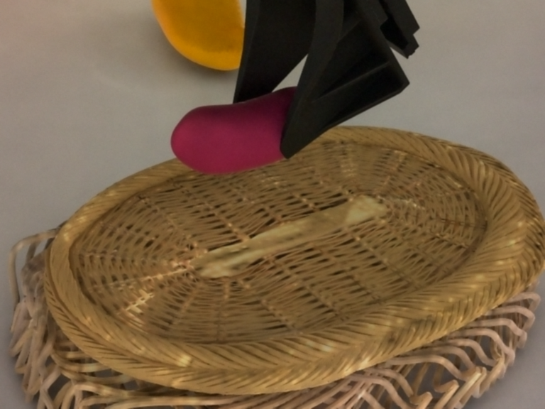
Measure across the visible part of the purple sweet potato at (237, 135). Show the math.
Physical span ≈ 3.8 cm
Opposite edges: (230, 103), (245, 170)
Span in the image = √((245 − 230)² + (170 − 103)²) = 69 px
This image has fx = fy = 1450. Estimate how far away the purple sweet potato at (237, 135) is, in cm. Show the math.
Distance = focal length × physical span ÷ span in the image = 1450 × 3.8 ÷ 69 = 79.9 cm
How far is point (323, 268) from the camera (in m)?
0.779
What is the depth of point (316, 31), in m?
0.772
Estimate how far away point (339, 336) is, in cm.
71.7
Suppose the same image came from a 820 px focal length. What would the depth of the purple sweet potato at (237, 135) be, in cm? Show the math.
Distance = focal length × physical span ÷ span in the image = 820 × 3.8 ÷ 69 = 45.2 cm
